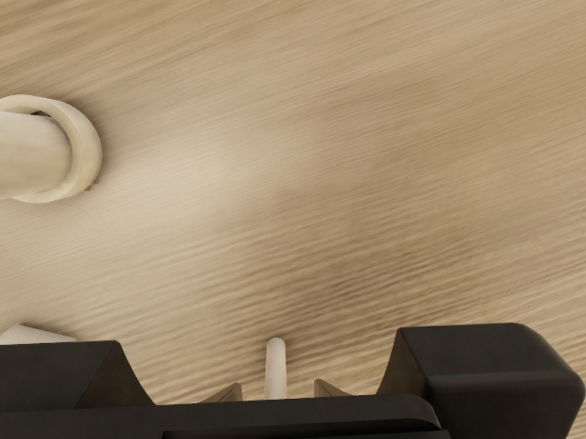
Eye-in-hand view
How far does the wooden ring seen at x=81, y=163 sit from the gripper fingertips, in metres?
0.121 metres
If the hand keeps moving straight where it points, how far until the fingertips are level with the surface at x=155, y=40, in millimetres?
63 millimetres
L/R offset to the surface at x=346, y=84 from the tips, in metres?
0.032 metres to the right
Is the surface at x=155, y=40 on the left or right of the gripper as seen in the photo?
left
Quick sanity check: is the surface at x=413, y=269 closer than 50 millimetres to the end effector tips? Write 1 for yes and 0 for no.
0
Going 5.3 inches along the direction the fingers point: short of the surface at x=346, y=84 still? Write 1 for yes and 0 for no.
0
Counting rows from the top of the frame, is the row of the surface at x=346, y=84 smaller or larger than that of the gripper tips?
smaller
